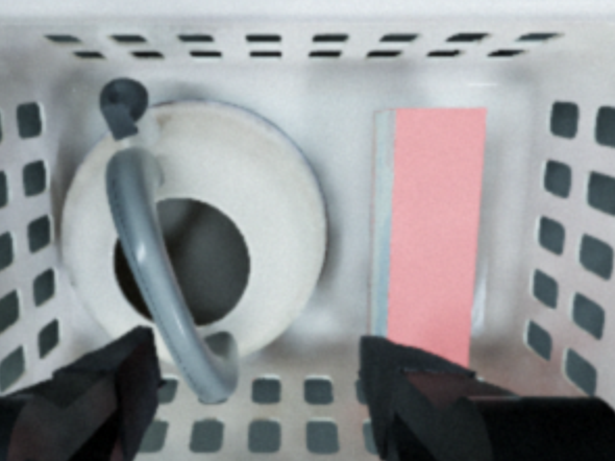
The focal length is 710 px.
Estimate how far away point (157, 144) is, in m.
0.286
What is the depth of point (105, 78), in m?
0.331
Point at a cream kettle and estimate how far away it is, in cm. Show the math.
Location: (163, 224)
Edges: (108, 334), (261, 114)
Size in the image = sqrt((261 - 108)^2 + (334 - 114)^2) = 268 px
Real size: about 11.8 cm
Distance from the camera = focal length * real size / size in the image = 710 * 11.8 / 268 = 31.3 cm
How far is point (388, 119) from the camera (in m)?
0.275
